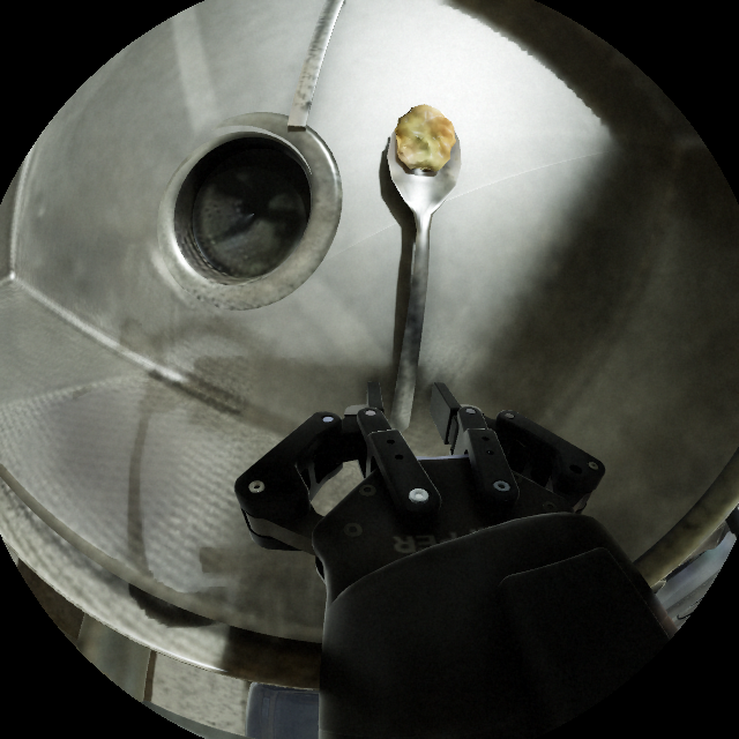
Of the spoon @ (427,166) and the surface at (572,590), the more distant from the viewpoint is the spoon @ (427,166).
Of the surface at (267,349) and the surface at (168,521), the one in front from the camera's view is the surface at (168,521).
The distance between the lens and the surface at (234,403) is 0.167 meters.
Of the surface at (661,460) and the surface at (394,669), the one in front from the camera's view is the surface at (394,669).
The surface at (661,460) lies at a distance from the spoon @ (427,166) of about 0.203 meters.
